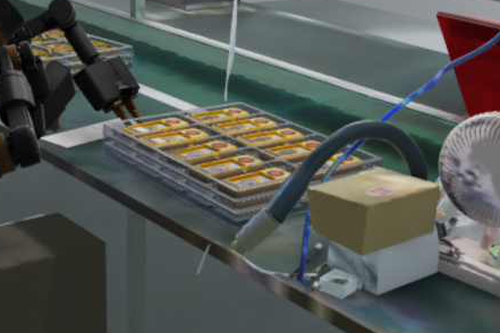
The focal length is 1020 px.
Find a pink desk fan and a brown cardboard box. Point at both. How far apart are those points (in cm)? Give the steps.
Pink desk fan: pixel (494, 190), depth: about 157.5 cm
Brown cardboard box: pixel (362, 218), depth: about 147.2 cm
Offset across the image: about 21.3 cm
Depth offset = 157.5 - 147.2 = 10.3 cm
Straight-line distance = sqrt(offset across the image^2 + depth offset^2) = sqrt(21.3^2 + 10.3^2) = 23.7 cm
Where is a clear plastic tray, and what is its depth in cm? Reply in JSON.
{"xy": [115, 131], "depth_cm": 211.1}
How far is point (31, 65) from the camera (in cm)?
190.2
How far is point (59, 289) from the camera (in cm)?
217.3
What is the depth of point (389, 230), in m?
1.509
